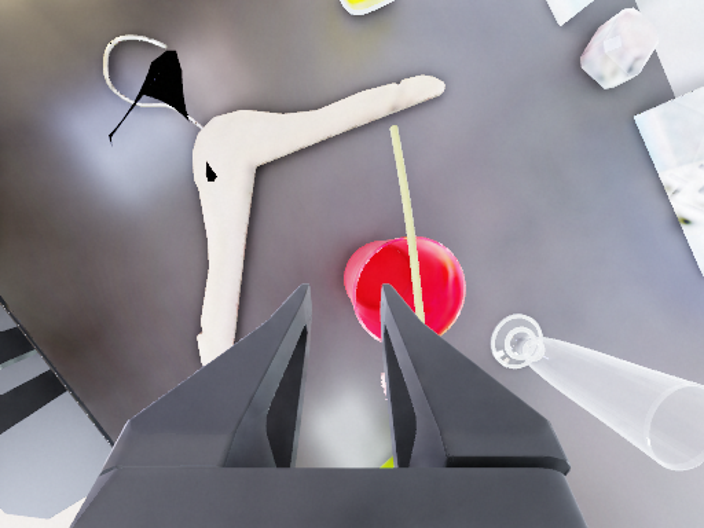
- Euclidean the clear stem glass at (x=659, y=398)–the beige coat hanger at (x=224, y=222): 0.299 metres.
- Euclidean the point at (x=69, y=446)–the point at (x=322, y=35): 0.959 metres.
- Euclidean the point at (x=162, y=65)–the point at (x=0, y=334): 0.823 metres.
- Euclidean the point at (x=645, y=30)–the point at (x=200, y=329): 0.442 metres.
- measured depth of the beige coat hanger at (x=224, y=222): 0.278 metres.
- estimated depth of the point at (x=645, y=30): 0.281 metres.
